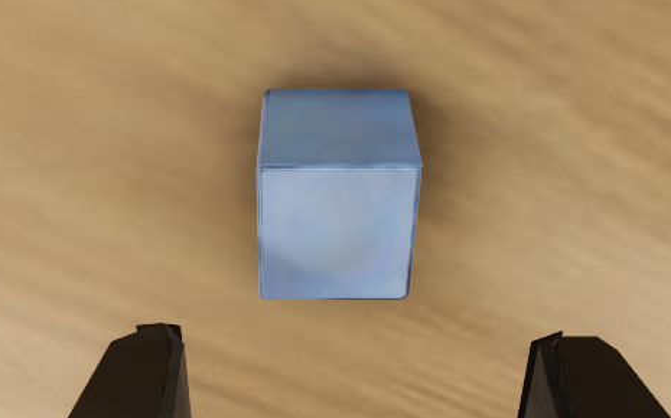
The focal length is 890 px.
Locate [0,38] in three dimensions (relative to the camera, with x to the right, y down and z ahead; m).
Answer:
(-0.063, -0.032, 0.165)

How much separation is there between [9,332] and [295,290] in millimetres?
82

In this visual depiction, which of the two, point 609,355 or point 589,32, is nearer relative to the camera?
point 609,355

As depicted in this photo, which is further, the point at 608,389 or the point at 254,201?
the point at 254,201

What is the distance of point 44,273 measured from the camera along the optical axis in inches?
7.73

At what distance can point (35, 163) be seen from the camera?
18.0 cm

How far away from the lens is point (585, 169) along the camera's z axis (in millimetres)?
186

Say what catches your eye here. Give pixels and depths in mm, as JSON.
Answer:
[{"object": "blue cube", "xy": [310, 228], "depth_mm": 156}]

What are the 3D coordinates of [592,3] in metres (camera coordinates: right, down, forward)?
(0.048, -0.038, 0.165)

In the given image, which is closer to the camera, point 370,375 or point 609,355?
point 609,355

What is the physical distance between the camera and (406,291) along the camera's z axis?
0.539ft

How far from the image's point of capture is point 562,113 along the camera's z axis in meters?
0.18

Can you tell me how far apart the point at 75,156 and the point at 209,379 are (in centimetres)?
6.8

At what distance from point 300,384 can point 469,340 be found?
0.139ft

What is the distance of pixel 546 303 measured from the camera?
206 mm

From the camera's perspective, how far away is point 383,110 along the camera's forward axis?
165mm

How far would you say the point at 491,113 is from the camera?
0.18m

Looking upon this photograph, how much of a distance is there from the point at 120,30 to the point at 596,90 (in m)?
0.09
